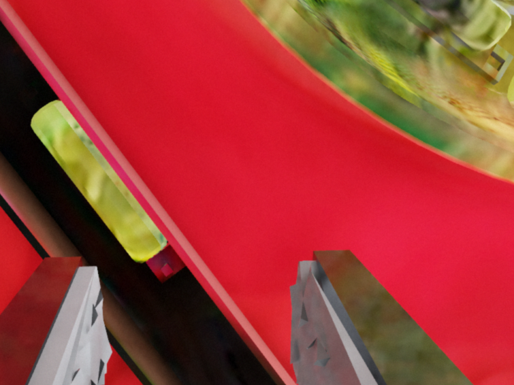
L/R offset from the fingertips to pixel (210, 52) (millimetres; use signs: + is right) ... 4
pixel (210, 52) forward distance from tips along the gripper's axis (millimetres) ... 78
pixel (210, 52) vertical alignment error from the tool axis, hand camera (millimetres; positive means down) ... -27
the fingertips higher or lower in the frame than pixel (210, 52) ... lower
